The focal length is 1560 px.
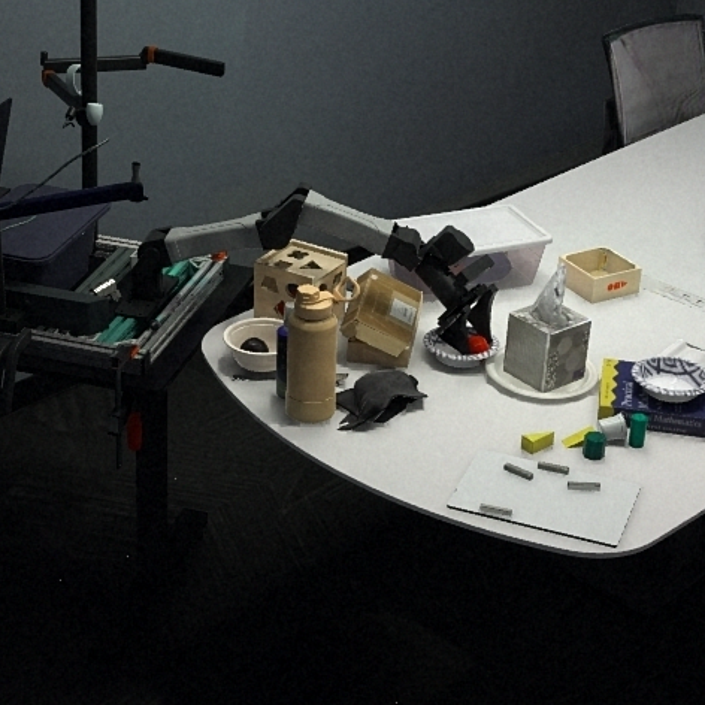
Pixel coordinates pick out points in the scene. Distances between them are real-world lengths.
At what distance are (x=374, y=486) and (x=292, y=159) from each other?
229.4 centimetres

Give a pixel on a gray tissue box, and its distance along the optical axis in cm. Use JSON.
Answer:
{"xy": [551, 357], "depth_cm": 296.7}

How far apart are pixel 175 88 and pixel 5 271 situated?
137.4 cm

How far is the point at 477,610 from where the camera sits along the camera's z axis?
3.596 meters

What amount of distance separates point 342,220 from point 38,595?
1.209 meters

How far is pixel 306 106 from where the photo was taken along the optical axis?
4.784 m

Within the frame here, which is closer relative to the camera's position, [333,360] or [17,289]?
[333,360]

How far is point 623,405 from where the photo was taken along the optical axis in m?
2.887

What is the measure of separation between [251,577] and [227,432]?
2.172ft

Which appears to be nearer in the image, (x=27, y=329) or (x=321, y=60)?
(x=27, y=329)

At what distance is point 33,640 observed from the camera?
3441 mm

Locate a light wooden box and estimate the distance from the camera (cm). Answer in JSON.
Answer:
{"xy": [584, 269], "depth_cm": 347.9}

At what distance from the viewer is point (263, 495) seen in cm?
398.4

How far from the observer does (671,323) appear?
3290 millimetres

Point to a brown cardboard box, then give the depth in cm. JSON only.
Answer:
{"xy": [380, 297], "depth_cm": 316.1}

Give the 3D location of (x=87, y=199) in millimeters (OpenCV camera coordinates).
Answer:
(-441, -255, 2593)

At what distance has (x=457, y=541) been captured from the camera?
3835 millimetres

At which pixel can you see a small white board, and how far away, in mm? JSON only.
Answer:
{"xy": [556, 517], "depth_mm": 2617}

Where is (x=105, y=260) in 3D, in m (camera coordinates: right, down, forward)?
(-0.546, -0.203, 3.443)

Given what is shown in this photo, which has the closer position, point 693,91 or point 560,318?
point 560,318

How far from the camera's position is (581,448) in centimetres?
282.7
